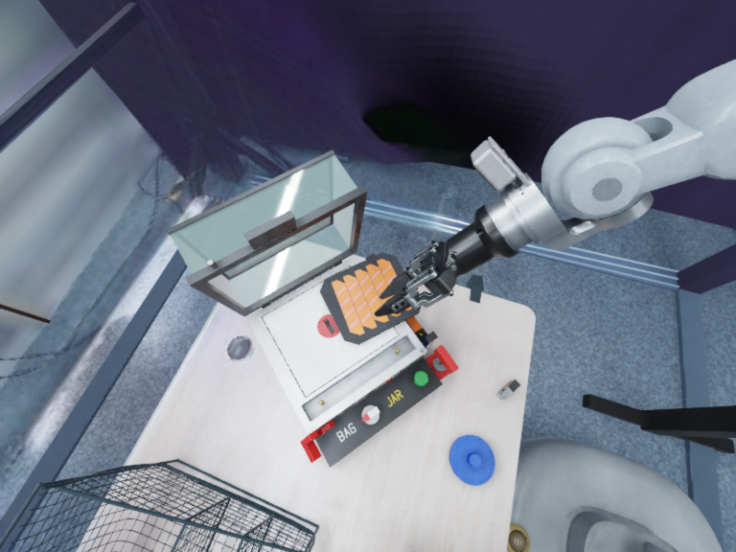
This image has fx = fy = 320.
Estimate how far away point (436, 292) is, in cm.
40.0
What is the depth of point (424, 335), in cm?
56.7
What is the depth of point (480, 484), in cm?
49.7
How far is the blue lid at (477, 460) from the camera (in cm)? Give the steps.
True span ≈ 7.2 cm
Edge pixels: (449, 460), (495, 460)
Span in pixels = 495 - 449 = 46 px
Depth = focal length · true span / span in pixels = 320 · 7.2 / 46 = 50.1 cm
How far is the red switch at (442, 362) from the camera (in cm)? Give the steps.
True span ≈ 4.3 cm
Edge pixels: (434, 350), (450, 373)
Span in pixels = √((450 - 434)² + (373 - 350)²) = 28 px
Depth = focal length · true span / span in pixels = 320 · 4.3 / 28 = 49.1 cm
